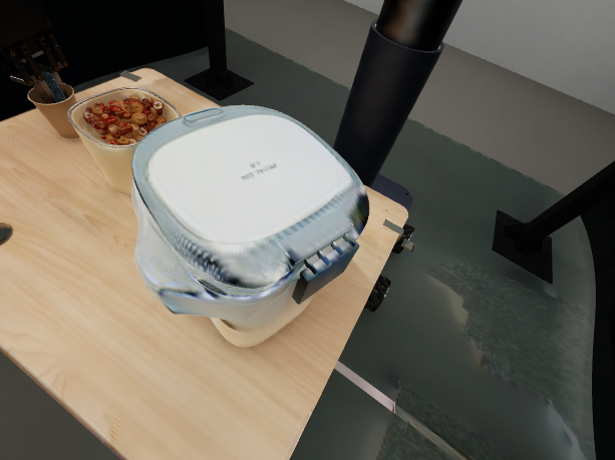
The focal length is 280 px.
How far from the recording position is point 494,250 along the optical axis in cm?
141.4

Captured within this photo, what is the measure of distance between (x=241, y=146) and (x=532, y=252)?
1711 millimetres

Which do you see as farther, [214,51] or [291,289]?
[214,51]

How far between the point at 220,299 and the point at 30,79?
558 millimetres

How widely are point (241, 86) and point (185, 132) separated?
71.57 inches

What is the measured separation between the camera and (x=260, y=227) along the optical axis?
22.3cm

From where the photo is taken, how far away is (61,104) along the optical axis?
1.692 feet

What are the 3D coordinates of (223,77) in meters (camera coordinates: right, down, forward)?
(-0.533, -0.960, 1.755)

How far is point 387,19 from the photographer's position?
52.7 cm

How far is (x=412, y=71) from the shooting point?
0.56m

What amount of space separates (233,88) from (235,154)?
181.4 cm

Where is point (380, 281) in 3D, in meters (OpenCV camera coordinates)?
(0.271, 0.191, 1.045)

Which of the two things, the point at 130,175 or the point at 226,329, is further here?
the point at 130,175

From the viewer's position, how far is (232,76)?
6.084 feet

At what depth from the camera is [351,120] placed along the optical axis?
0.69 meters

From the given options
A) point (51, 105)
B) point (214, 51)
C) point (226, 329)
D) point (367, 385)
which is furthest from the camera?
point (214, 51)

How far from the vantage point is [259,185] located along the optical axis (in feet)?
0.81
